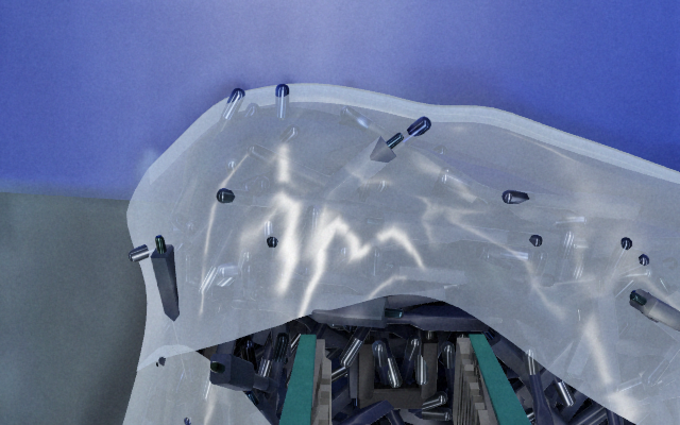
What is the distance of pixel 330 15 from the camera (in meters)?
0.215

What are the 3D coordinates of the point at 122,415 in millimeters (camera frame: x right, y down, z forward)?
(-76, 71, 273)

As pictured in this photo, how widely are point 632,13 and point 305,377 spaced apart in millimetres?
132

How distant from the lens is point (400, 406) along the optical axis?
0.771 feet

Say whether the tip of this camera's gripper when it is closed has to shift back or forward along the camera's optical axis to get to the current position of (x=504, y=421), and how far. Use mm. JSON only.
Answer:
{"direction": "back", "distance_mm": 42}

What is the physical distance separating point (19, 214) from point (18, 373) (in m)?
0.060

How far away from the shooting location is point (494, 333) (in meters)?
0.227

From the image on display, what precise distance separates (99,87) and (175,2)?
3.4cm

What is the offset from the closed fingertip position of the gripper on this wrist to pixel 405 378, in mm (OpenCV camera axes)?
(6, 7, 33)

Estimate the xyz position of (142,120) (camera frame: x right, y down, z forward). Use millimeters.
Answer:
(-57, -27, 227)

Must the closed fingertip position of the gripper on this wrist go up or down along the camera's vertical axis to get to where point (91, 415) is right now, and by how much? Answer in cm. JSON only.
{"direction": "down", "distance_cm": 2.8}

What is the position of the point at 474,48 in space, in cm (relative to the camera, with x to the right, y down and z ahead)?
(3.8, -4.6, 21.8)

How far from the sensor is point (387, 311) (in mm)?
201

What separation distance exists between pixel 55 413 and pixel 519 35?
0.199m

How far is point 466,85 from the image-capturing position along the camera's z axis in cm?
22.2

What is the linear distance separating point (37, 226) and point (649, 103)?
0.617 feet

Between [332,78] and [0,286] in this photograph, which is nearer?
[332,78]

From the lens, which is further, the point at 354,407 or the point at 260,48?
the point at 354,407

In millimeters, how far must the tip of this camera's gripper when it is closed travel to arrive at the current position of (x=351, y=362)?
23

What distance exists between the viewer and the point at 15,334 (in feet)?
0.854

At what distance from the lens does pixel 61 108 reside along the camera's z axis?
8.89 inches

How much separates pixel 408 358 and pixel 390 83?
8.0cm

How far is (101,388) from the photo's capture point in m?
0.268

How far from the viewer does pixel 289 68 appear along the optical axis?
0.221 meters

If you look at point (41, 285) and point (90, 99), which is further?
point (41, 285)
